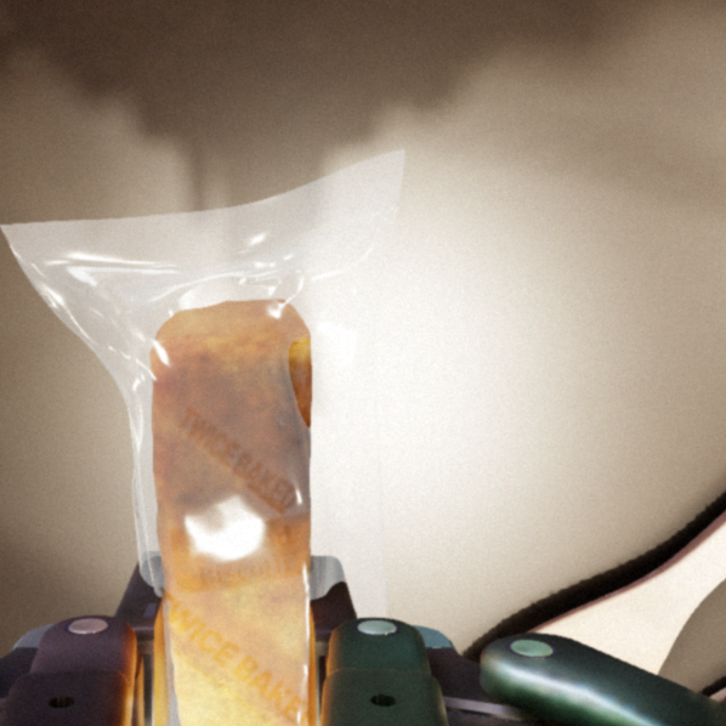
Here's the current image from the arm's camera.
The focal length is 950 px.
> Figure out whether the surface at (x=499, y=188) or the wooden spoon at (x=634, y=624) is nearer the camera.
the surface at (x=499, y=188)
> does the surface at (x=261, y=22) sit further than 50 cm away from the lens
Yes or no?
no
> The surface at (x=287, y=89) vs the surface at (x=28, y=606): is the first one nearer the camera? Yes or no?
yes
> closer one? the surface at (x=81, y=41) / the surface at (x=448, y=537)
the surface at (x=81, y=41)
